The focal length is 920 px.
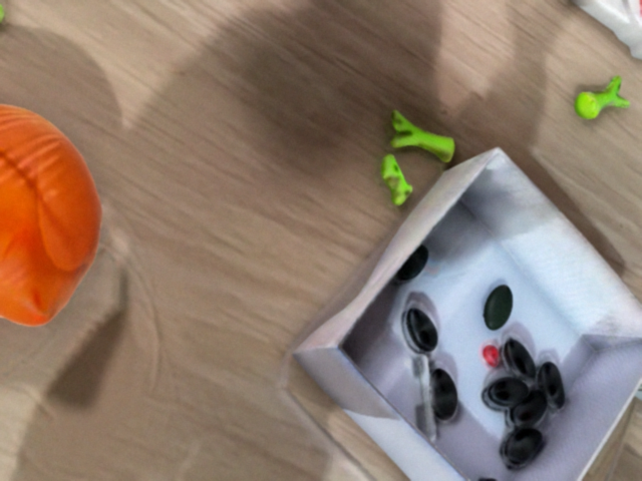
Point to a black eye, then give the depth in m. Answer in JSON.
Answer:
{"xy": [547, 374], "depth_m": 0.259}

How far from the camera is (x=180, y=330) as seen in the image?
0.22m

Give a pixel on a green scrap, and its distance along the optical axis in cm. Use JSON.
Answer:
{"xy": [590, 101], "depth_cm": 28.0}

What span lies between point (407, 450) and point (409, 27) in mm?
120

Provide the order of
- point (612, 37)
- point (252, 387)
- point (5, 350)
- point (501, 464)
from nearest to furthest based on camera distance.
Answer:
point (5, 350)
point (252, 387)
point (501, 464)
point (612, 37)

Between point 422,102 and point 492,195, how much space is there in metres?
0.04

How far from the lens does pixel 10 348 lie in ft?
0.68

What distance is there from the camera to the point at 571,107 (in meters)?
0.29

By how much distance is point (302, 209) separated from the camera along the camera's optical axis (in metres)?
0.24

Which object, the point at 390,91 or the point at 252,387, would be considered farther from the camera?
the point at 390,91

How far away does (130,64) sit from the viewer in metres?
0.23

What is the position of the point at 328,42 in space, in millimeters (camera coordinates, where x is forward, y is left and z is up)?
(254, -2, 55)

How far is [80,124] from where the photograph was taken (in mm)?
221

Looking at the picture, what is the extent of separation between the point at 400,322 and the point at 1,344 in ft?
0.33

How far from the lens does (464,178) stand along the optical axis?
238mm

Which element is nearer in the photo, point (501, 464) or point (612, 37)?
point (501, 464)

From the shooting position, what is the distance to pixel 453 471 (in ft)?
0.71

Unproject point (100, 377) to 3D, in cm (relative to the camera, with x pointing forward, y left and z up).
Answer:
(21.4, 5.1, -3.2)
